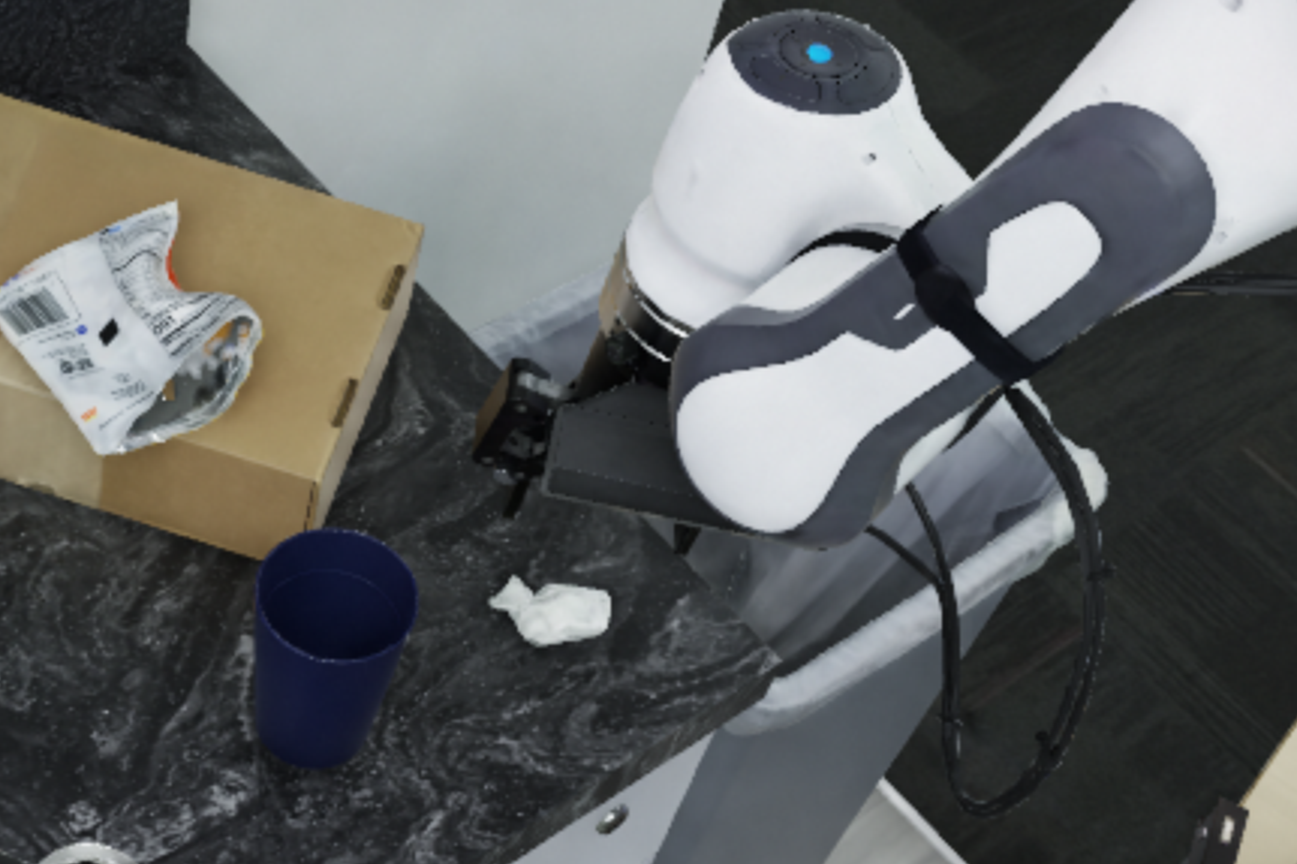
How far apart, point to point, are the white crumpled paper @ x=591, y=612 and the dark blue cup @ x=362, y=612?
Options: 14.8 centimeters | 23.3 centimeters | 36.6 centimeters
14.8 centimeters
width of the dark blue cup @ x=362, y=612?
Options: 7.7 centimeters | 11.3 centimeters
7.7 centimeters
